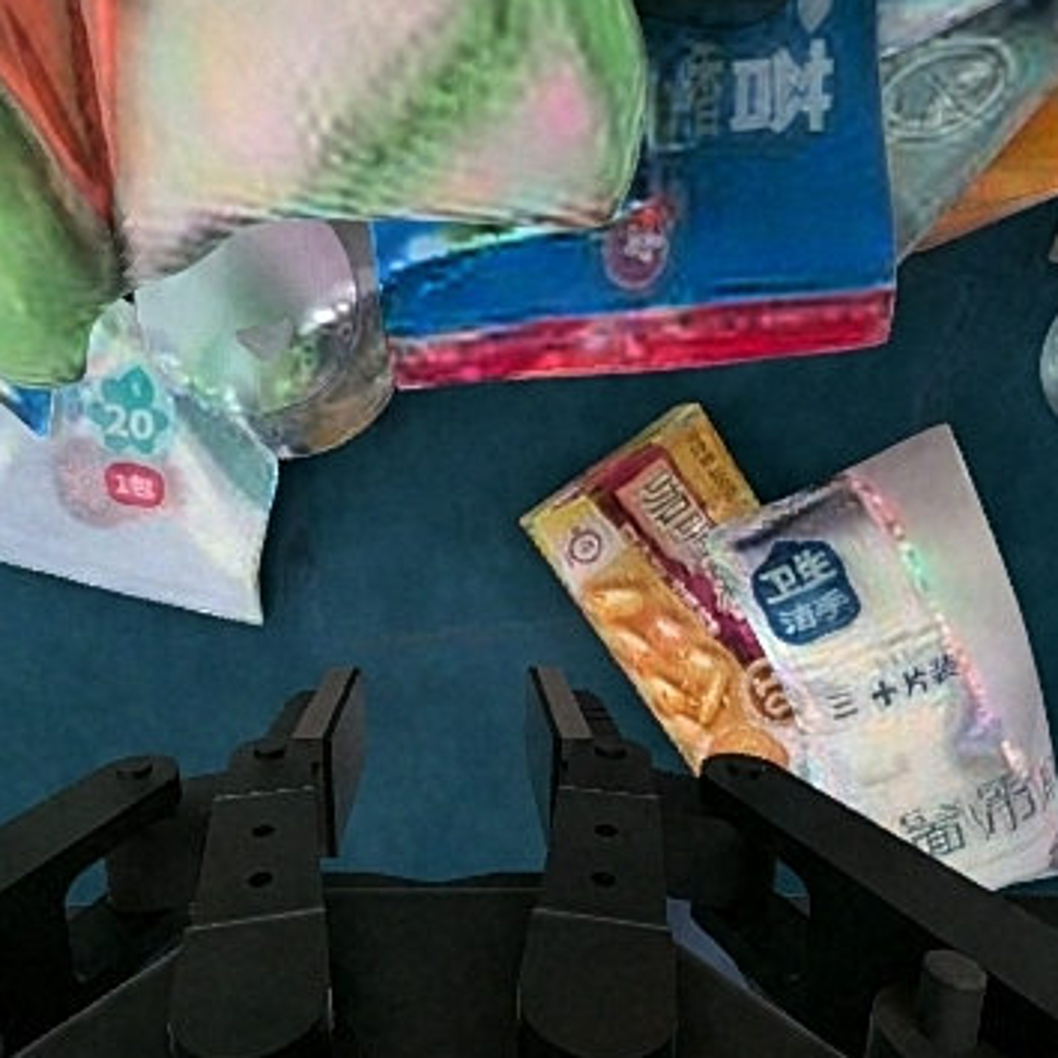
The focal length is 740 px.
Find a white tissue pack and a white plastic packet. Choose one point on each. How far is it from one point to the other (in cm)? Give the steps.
White tissue pack: pixel (859, 551), depth ≈ 24.0 cm
White plastic packet: pixel (58, 509), depth ≈ 26.8 cm
Difference across the image ≈ 27.4 cm
Depth difference = 26.8 − 24.0 = 2.8 cm
Distance = √(difference across the image² + depth difference²) = √(27.4² + 2.8²) = 27.5 cm
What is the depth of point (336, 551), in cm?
29.8
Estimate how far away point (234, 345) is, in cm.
22.3
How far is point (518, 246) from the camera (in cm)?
18.2
